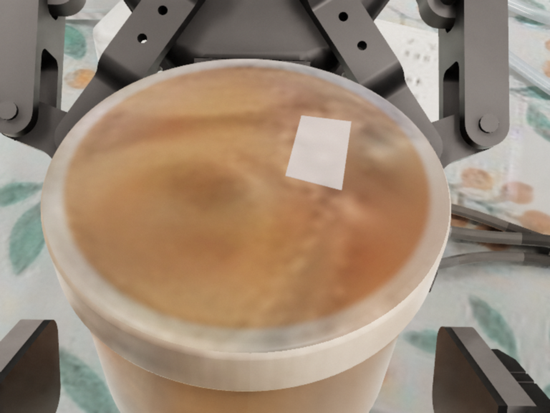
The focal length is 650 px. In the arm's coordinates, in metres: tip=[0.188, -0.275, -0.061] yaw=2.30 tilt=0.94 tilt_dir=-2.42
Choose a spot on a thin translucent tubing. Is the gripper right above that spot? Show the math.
Thin translucent tubing: pixel (526, 71)
Going straight down, the gripper lands at: (247, 403)
Offset right in the image: about 0.175 m
Offset up in the image: about 0.265 m
Image right, in the arm's axes = (cos(yaw), sin(yaw)) = (cos(2.30), sin(2.30)) = (-0.666, 0.746)
Image up, in the arm's axes = (-sin(yaw), cos(yaw)) = (-0.746, -0.666)
Move = offset right * image right + offset up * image up = 0.175 * (-0.666, 0.746) + 0.265 * (-0.746, -0.666) = (-0.314, -0.046) m
Goal = tip + move = (0.188, -0.275) + (-0.314, -0.046) = (-0.126, -0.321) m
Distance to move = sqrt((-0.314)^2 + (-0.046)^2) = 0.317 m
Lined up (within 0.02 m)? 0.317 >= 0.02, so no
